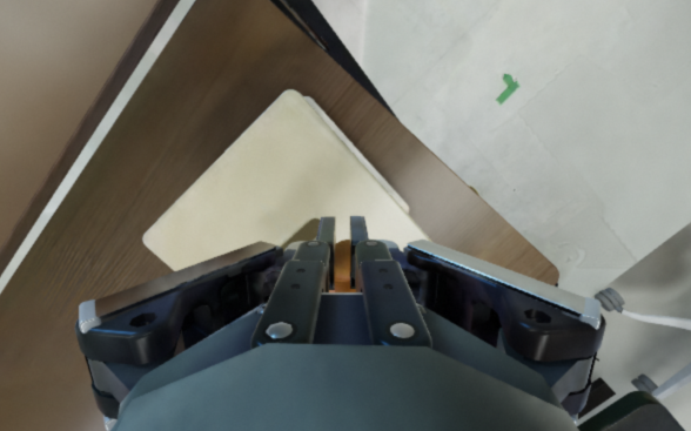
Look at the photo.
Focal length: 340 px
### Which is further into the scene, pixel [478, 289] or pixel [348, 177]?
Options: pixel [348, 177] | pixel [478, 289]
pixel [348, 177]

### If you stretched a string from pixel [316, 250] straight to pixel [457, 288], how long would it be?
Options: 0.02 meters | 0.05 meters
0.05 meters

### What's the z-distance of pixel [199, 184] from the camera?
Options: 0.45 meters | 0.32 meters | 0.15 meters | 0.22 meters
0.22 meters

